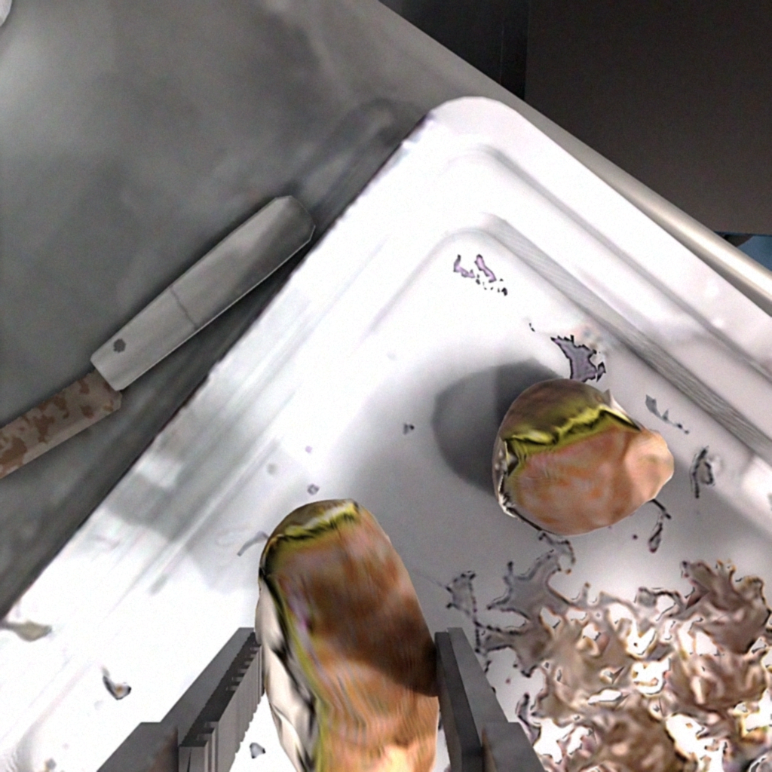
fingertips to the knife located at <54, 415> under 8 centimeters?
no

